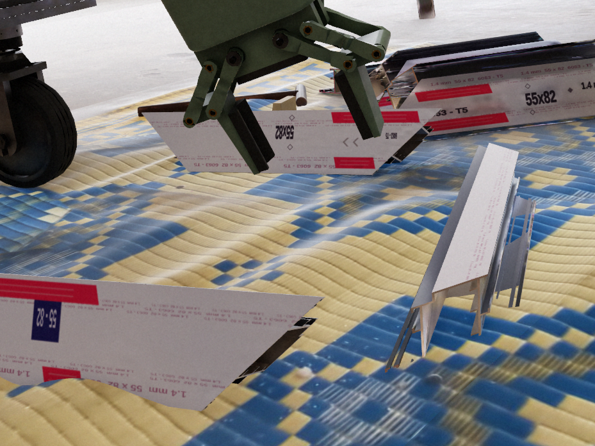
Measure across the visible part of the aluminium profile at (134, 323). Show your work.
Physical size ≈ 7.6 cm
Opposite edges: (130, 392), (138, 283)
Size in pixels = √((138 − 130)² + (392 − 283)²) = 109 px
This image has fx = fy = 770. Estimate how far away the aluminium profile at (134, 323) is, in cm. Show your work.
Distance from the camera = focal length × physical size ÷ size in pixels = 770 × 7.6 ÷ 109 = 53.7 cm
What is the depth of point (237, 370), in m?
0.508
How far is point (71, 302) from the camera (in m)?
0.560
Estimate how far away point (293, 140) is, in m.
0.981
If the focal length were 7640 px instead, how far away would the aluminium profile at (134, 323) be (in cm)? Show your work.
Distance from the camera = focal length × physical size ÷ size in pixels = 7640 × 7.6 ÷ 109 = 532.7 cm
